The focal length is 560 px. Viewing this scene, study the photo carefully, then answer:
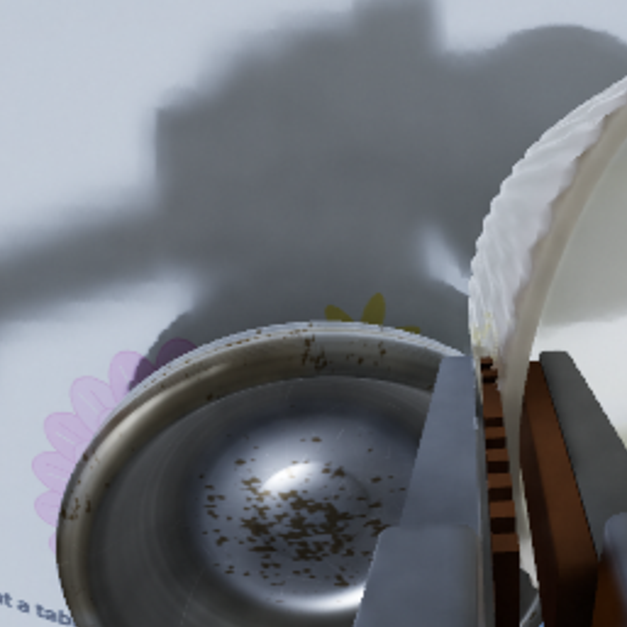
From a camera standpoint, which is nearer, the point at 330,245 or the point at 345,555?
the point at 330,245

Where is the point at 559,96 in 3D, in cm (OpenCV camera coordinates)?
(9.0, -8.8, 19.1)

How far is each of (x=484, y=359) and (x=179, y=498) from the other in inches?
6.79

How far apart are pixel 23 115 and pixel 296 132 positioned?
10.2 centimetres

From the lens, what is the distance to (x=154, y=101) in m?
0.183

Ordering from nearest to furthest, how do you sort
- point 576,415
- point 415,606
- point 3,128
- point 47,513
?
1. point 415,606
2. point 576,415
3. point 3,128
4. point 47,513

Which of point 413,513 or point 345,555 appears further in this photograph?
point 345,555

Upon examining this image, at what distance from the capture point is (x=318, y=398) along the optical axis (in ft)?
0.665

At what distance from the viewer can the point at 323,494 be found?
0.706ft

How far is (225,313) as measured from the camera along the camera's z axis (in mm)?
207

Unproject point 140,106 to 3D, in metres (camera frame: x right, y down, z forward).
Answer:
(-0.064, -0.073, 0.183)

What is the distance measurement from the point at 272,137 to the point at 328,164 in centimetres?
2.2

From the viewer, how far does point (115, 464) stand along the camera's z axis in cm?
14.9

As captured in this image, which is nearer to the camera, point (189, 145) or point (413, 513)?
point (413, 513)

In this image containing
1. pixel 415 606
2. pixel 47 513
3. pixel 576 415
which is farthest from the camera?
pixel 47 513

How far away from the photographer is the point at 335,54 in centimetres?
18.3

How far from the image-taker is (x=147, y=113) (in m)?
0.184

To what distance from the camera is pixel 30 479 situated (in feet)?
0.716

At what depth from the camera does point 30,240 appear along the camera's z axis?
19.2 cm

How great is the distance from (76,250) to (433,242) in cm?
13.3

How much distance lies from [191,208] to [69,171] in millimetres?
49

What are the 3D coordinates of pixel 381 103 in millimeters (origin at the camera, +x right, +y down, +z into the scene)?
(21, -75, 189)

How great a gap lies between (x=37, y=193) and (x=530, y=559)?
0.644 ft
